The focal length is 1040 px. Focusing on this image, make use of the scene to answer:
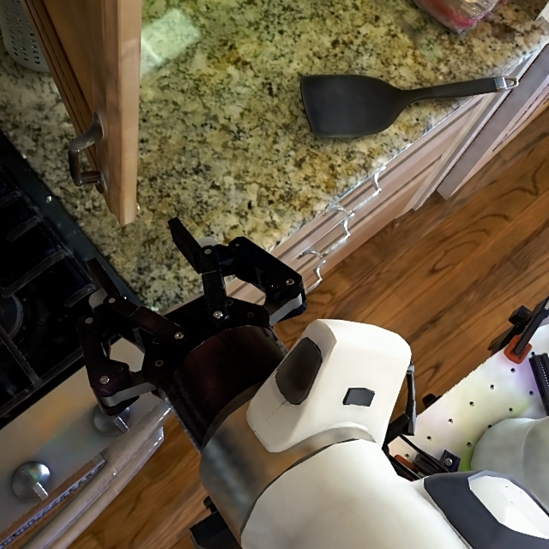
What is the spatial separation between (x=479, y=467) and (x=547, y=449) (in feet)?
1.151

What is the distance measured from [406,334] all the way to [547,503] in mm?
1366

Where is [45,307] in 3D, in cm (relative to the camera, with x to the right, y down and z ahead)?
(-30.1, 4.3, 136.4)

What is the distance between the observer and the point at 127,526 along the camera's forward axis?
2160mm

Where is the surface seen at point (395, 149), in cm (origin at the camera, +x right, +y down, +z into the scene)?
(17.3, -17.8, 148.3)

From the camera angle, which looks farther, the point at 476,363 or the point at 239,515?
the point at 476,363

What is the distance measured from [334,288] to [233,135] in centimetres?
97.2

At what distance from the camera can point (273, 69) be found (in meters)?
1.491

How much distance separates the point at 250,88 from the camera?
1477mm

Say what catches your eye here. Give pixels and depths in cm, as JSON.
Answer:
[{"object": "spatula", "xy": [324, 111], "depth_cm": 145.4}, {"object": "stove knob", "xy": [27, 474], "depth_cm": 125.6}, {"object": "stove grate", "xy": [39, 268], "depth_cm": 133.1}]

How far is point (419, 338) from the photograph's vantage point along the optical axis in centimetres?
237.1

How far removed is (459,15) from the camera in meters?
1.511

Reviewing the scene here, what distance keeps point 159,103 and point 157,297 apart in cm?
28.1

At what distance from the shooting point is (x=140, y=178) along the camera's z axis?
1414 millimetres

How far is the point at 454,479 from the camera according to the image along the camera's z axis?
20.76 inches

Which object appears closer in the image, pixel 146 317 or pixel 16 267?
pixel 146 317

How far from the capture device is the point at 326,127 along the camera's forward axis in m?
1.447

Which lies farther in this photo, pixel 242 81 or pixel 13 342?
pixel 242 81
